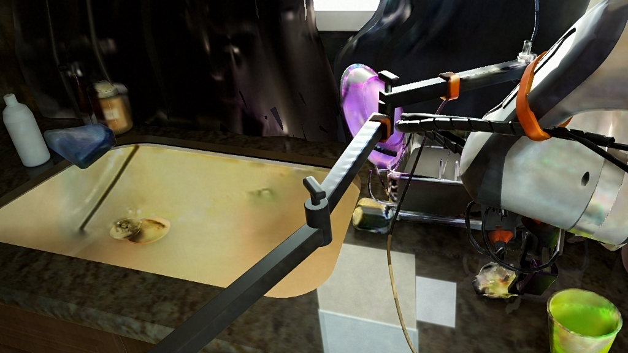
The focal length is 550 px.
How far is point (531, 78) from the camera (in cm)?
42.8
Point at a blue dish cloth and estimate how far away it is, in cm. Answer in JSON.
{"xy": [94, 144], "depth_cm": 129.5}
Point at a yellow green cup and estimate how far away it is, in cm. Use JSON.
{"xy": [575, 311], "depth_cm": 70.7}
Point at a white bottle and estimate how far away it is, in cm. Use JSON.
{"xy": [28, 144], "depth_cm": 128.8}
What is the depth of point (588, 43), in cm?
35.3
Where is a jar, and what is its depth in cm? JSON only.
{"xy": [118, 115], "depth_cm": 139.5}
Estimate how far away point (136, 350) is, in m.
0.920
